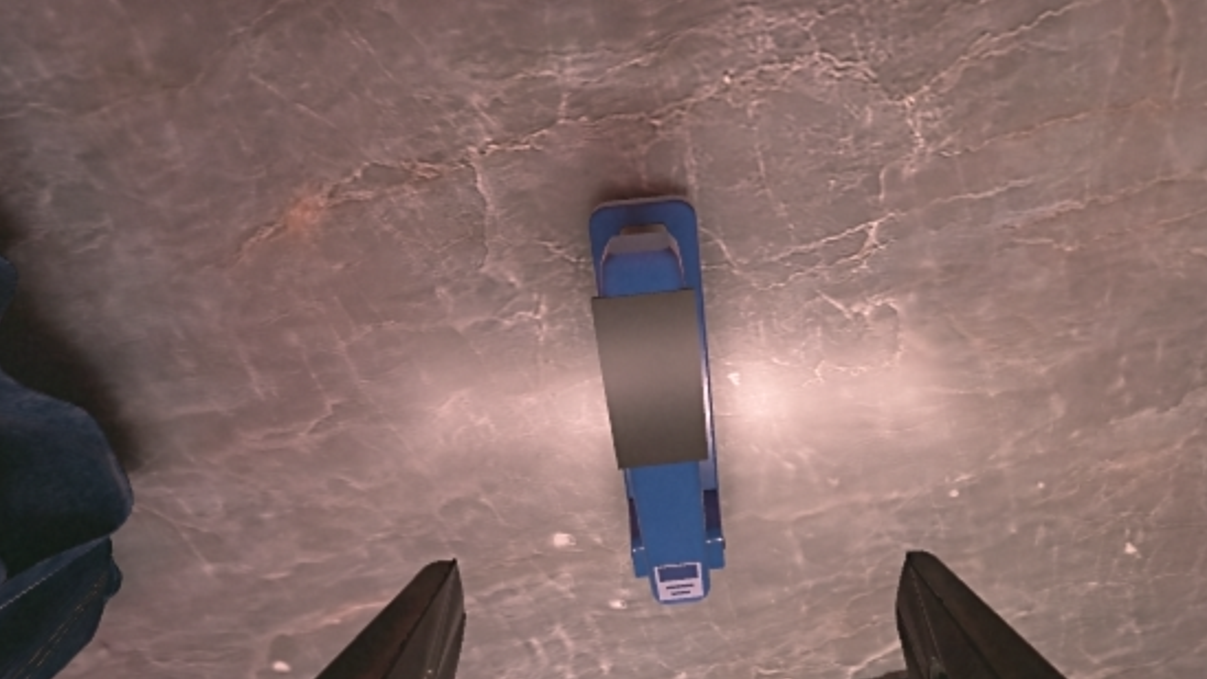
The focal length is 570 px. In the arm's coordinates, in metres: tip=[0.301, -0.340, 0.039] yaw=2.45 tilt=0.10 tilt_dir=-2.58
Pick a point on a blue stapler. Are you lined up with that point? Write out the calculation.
Blue stapler: at (658, 420)
Where the gripper would land: (670, 374)
Offset right in the picture ~ -0.004 m
Offset up in the picture ~ -0.016 m
Picture right, in the arm's axes = (cos(yaw), sin(yaw)) = (cos(2.45), sin(2.45)) = (-0.770, 0.638)
Picture up, in the arm's axes = (-sin(yaw), cos(yaw)) = (-0.638, -0.770)
Move = offset right * picture right + offset up * picture up = -0.004 * (-0.770, 0.638) + (-0.016) * (-0.638, -0.770) = (0.013, 0.010) m
Target = tip + move = (0.301, -0.340) + (0.013, 0.010) = (0.314, -0.330) m
Distance to move = sqrt(0.013**2 + 0.010**2) = 0.016 m
Lined up (within 0.02 m)? 0.016 < 0.02, so yes
